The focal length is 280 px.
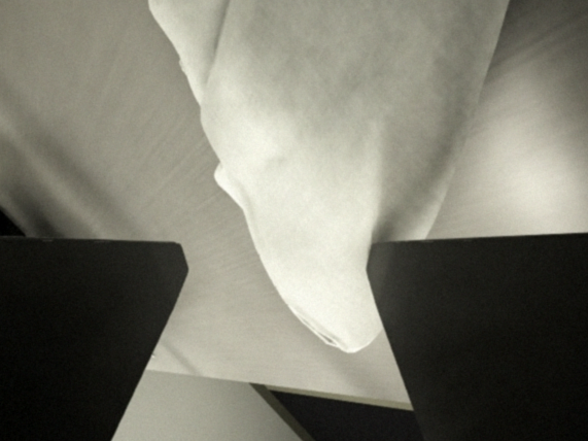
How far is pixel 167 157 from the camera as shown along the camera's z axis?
0.209 m

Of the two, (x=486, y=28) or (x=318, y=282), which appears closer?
(x=486, y=28)

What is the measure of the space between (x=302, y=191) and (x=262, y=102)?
30mm

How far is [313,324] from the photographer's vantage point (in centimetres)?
10.7

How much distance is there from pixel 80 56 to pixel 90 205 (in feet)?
0.596

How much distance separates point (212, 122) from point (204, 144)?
0.298 ft

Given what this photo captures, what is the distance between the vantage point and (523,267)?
30 mm

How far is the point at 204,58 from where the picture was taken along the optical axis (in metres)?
0.111

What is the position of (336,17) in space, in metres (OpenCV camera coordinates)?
(0.010, -0.048, 0.065)

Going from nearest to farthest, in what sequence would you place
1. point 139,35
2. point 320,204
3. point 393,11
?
1. point 393,11
2. point 320,204
3. point 139,35

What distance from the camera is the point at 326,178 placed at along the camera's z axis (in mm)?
81

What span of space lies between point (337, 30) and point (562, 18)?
7.8 centimetres

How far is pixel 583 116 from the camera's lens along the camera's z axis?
0.097 m

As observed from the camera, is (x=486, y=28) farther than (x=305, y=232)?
No

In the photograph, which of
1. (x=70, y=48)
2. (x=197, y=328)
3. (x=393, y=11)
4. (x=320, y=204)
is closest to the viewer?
(x=393, y=11)

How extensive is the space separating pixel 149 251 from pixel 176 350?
49.9 cm

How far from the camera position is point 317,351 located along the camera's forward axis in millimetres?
263

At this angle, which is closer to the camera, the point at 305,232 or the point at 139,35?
the point at 305,232

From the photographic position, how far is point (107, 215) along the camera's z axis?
311 mm

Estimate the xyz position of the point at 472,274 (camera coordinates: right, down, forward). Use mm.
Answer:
(25, 7, 38)

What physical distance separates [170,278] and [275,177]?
4.5 cm

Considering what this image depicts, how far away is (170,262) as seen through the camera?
7.4cm

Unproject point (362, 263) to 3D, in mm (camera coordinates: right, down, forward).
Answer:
(22, 14, 89)
